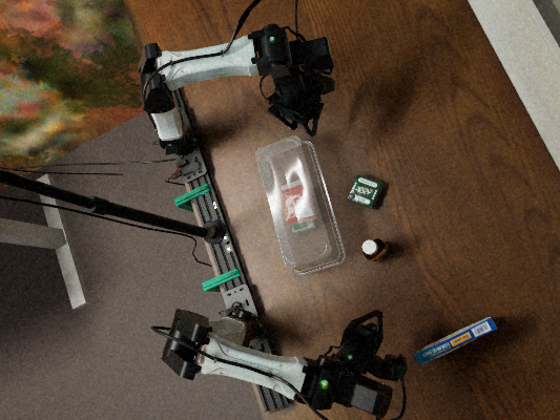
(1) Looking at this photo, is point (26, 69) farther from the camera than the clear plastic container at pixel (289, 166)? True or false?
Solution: true
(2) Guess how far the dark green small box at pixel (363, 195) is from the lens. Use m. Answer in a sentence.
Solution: It's roughly 1.37 meters from the lens.
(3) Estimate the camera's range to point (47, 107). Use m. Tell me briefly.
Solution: 2.24 meters or so.
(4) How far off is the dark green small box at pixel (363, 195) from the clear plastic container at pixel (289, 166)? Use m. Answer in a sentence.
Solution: That's roughly 0.18 meters.
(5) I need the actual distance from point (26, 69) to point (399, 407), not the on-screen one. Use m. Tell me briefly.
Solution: Somewhere around 1.60 meters.
